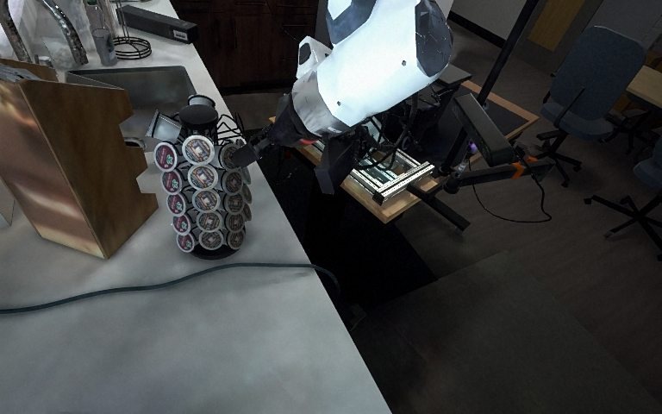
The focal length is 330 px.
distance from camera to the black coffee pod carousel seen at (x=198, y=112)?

approx. 0.583 m

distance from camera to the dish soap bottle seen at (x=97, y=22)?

approx. 1.197 m

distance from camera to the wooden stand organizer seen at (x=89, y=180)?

approx. 0.612 m

